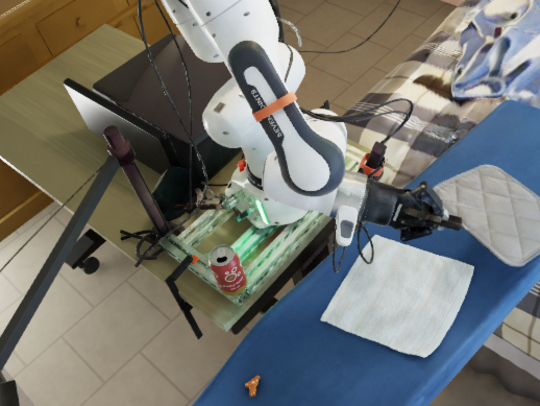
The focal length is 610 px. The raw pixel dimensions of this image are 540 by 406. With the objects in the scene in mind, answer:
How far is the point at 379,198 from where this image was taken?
103.5cm

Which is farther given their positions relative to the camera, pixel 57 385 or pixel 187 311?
pixel 57 385

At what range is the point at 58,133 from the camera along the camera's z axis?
6.120 ft

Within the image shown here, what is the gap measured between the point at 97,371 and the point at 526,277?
64.11 inches

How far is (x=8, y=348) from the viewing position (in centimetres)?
102.0

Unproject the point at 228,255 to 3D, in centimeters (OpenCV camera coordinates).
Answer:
(-8.4, 10.8, 125.9)

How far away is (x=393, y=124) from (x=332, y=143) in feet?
2.812

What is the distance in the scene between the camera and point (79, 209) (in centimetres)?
118.4

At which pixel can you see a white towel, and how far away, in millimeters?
(391,294), 1190 millimeters

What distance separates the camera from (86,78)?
2.020 metres

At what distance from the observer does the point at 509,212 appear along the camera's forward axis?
1.103 m

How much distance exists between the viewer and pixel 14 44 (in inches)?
93.78

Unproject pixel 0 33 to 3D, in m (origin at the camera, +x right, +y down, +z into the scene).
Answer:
(-0.996, -0.625, 2.318)

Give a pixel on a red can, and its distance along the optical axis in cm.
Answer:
(228,271), 125.4 cm

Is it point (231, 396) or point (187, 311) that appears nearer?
point (231, 396)

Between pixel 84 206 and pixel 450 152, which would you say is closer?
pixel 84 206

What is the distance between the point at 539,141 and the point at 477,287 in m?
0.435

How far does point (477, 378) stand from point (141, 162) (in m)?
1.268

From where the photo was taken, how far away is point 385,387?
1.069 m
